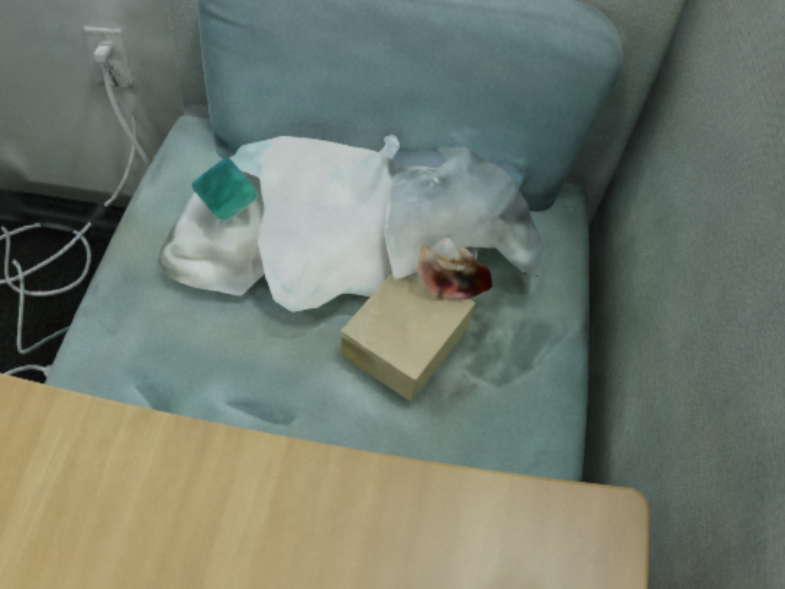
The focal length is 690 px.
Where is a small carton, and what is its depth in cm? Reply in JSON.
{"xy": [378, 332], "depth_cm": 71.0}
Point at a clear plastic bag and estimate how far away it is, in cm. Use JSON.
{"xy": [472, 203], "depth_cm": 74.1}
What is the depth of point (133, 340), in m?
0.770
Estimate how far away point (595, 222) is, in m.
0.988
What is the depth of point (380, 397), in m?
0.742
